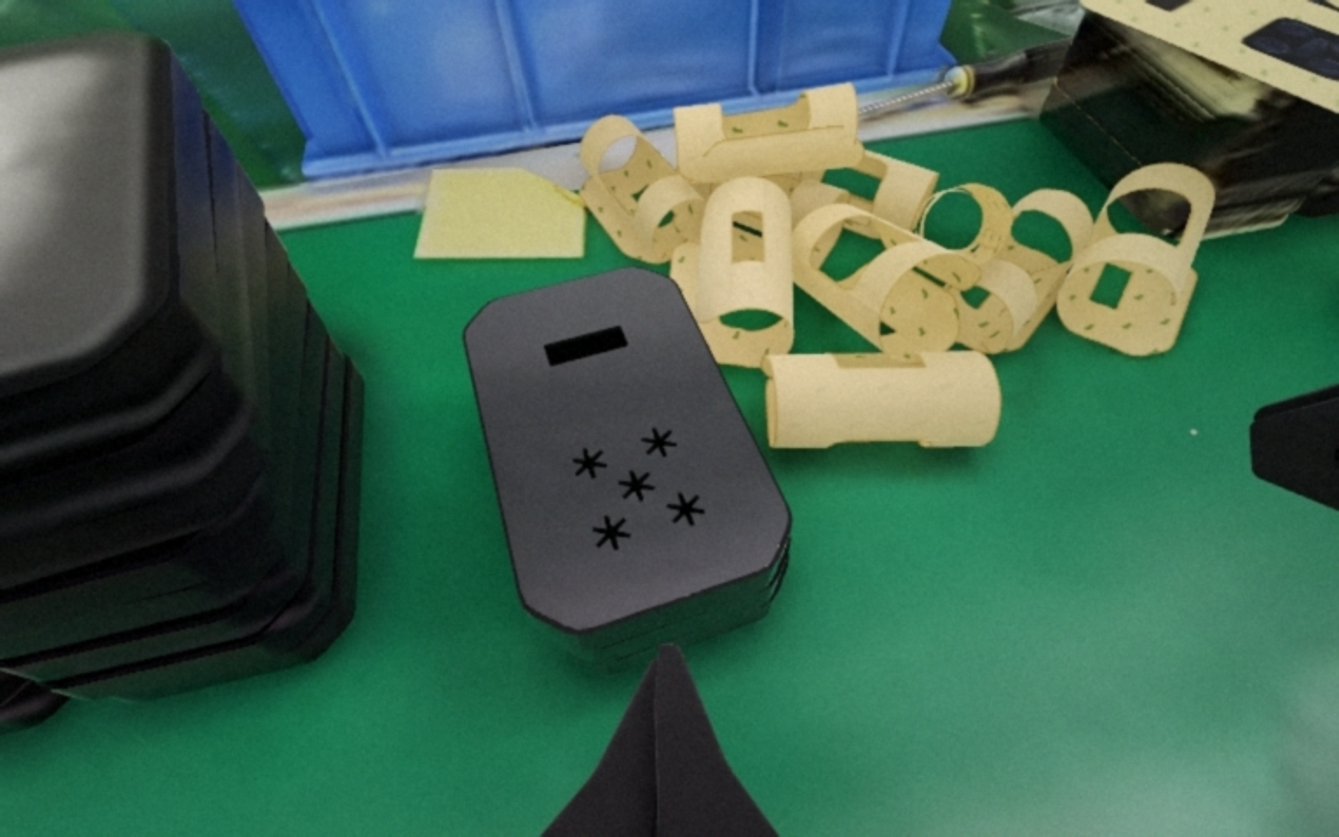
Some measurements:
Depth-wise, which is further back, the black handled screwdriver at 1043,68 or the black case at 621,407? the black handled screwdriver
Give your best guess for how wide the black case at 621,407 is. about 9.0 centimeters
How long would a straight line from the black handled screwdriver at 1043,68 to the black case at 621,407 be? about 41.7 centimeters
